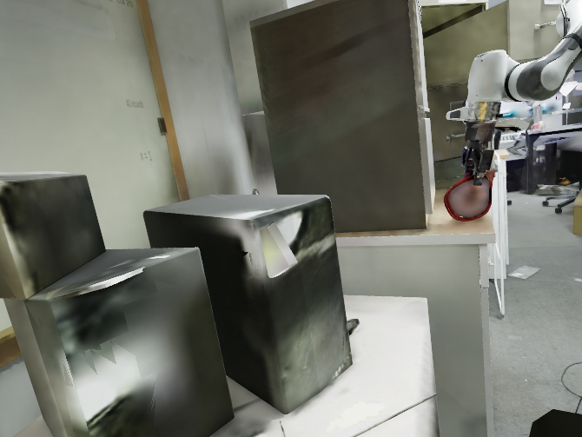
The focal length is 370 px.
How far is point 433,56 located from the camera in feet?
4.83

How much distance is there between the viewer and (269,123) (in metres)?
1.19

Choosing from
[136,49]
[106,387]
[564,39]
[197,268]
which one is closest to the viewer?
[106,387]

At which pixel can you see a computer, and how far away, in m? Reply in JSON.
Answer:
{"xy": [95, 354], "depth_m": 0.504}

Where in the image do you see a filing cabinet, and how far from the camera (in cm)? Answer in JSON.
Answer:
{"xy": [341, 47], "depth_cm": 105.1}

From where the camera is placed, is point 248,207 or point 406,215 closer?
point 248,207

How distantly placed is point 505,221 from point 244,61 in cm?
208.6

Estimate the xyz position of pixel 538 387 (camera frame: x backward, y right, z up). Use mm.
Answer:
(-1636, 1074, -734)

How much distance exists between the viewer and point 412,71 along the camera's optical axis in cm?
100.3

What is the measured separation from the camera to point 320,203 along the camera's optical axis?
2.276 ft

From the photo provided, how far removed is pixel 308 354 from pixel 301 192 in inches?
24.23

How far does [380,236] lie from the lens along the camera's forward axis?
42.88 inches

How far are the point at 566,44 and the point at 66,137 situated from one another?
1.24m

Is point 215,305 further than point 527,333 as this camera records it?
No

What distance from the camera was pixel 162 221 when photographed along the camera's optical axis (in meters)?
0.85

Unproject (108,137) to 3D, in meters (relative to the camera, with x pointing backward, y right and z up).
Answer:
(-1.020, -0.506, 0.223)

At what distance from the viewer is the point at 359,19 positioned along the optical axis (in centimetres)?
101.8

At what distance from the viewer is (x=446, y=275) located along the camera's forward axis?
105.2cm

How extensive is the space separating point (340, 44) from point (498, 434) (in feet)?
4.95
